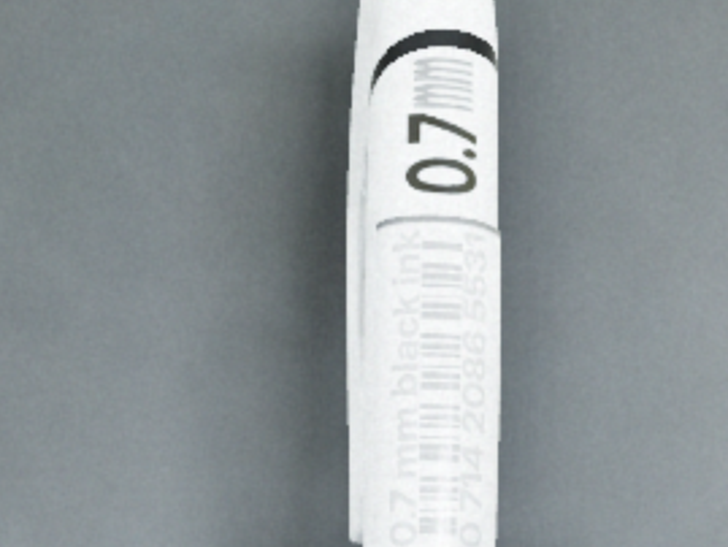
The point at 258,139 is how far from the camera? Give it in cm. 15.4 centimeters
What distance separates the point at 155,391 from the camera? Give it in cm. 15.0 centimeters
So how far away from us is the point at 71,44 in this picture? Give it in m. 0.157 meters
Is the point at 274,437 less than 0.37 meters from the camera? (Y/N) Y
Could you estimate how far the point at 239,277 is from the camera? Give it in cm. 15.1 centimeters
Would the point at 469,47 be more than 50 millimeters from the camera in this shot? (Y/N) Y
